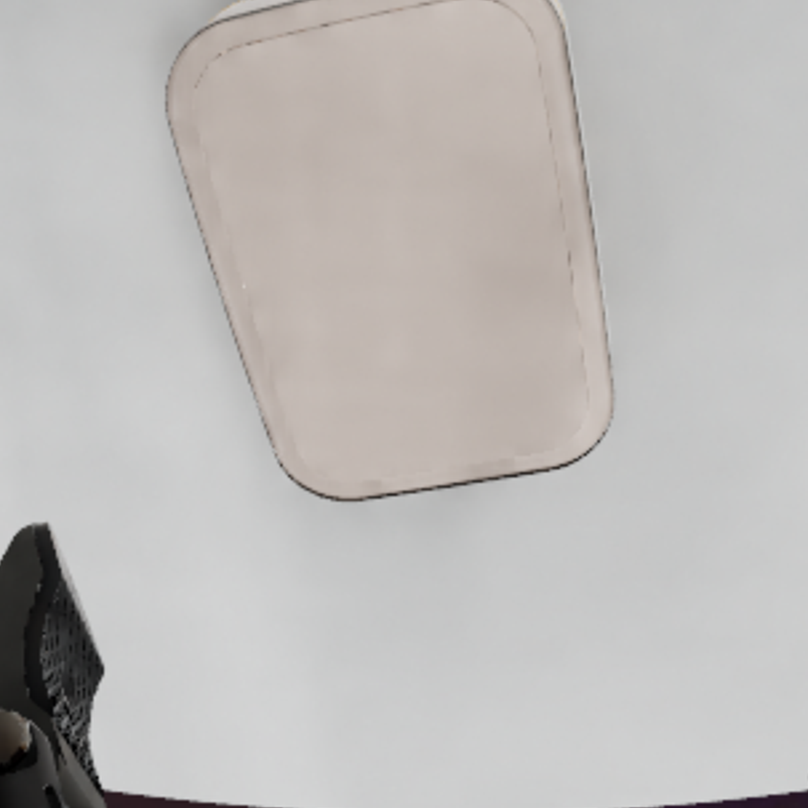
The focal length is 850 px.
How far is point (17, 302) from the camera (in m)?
0.25
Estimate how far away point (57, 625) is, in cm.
9.9
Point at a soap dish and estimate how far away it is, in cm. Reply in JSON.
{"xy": [361, 161], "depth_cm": 17.8}
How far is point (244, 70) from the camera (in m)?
0.17
